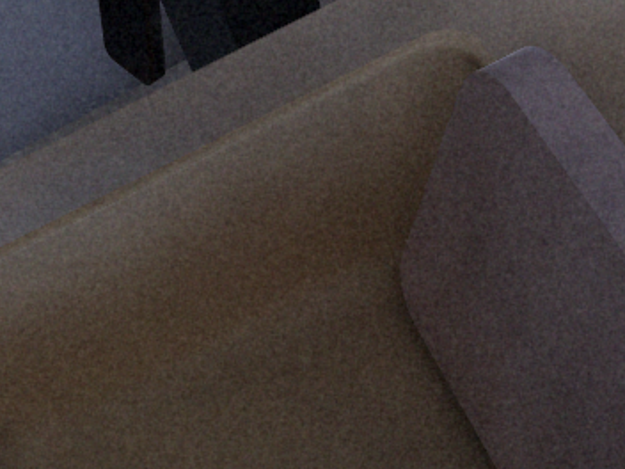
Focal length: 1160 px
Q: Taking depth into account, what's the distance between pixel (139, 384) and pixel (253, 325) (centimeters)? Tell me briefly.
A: Best guess: 7.7 cm.
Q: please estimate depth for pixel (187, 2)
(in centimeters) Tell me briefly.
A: It's roughly 113.0 cm from the lens.
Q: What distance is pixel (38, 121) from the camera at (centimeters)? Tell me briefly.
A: I'd estimate 156.0 cm.
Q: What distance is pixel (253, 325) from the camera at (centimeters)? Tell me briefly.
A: Its depth is about 70.3 cm.
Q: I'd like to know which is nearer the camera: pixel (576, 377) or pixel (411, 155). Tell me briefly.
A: Pixel (576, 377) is closer.
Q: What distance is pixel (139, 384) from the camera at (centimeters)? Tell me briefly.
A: Somewhere near 69.8 cm.
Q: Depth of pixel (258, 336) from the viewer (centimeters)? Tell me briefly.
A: The camera is 70.4 cm from pixel (258, 336).
